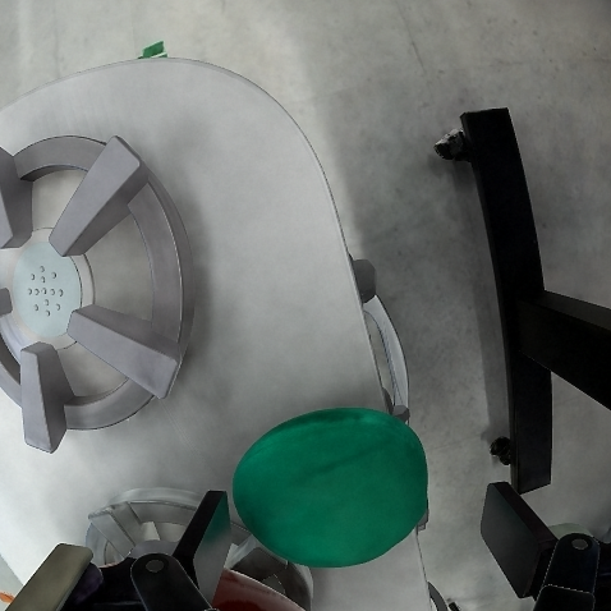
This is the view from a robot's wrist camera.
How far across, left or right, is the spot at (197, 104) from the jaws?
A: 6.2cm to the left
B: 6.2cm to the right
A
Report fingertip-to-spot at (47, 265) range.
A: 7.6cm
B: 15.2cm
B
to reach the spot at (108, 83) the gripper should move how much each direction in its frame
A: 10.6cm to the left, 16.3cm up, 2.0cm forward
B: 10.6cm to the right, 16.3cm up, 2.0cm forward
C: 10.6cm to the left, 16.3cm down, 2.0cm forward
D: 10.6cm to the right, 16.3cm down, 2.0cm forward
A
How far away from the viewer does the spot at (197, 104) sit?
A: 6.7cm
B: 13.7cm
B
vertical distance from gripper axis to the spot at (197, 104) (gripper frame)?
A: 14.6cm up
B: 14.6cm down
A
